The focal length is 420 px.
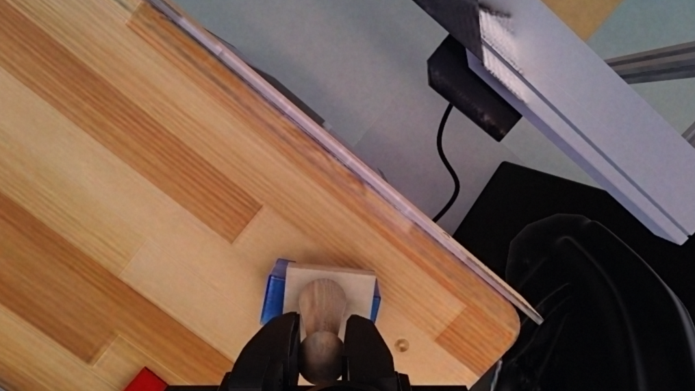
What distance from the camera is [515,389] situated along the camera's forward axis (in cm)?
39.1

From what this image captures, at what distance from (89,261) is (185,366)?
3.39 inches

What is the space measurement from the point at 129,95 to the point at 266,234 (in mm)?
107

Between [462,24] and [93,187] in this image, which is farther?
[93,187]

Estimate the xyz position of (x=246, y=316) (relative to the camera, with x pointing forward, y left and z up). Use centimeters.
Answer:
(25.8, 6.2, -7.4)

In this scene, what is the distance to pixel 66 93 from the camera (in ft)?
0.764

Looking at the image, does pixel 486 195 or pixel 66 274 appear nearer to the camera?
pixel 66 274

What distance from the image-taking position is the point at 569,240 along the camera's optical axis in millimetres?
414

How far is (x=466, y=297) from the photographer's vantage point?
25.7 centimetres

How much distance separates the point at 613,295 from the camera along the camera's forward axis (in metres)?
0.328

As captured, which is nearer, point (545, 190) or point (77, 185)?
point (77, 185)

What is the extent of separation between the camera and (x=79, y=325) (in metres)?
0.259

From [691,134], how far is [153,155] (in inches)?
12.65

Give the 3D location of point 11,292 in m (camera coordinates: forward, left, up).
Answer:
(0.254, 0.201, -0.058)

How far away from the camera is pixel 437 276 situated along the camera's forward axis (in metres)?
0.254

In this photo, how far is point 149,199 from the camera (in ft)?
0.801

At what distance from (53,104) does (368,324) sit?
208 mm

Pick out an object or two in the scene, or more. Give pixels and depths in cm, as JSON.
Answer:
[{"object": "wooden pin", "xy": [317, 320], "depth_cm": 18.1}]
